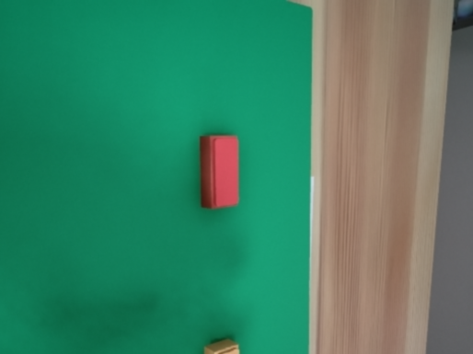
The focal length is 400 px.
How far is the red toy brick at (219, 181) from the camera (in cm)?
17.5
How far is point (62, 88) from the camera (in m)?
0.14
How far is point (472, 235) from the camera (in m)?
1.76
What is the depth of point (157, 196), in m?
0.17
